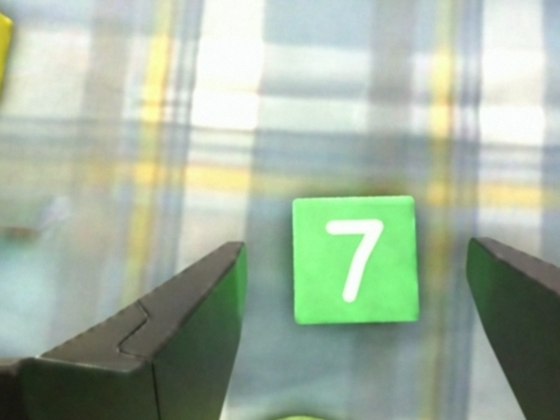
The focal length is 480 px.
To line the gripper up with pixel (449, 302), it needs to move 1.2 inches to the right.
The separation between the fingertips and pixel (373, 250) measures 0.3 inches.
Measured left/right from the fingertips, pixel (9, 158) sits 4.1 inches to the left.
The forward distance from the fingertips along the gripper's pointing direction to the green cube seen at (363, 248) is 0.2 inches.
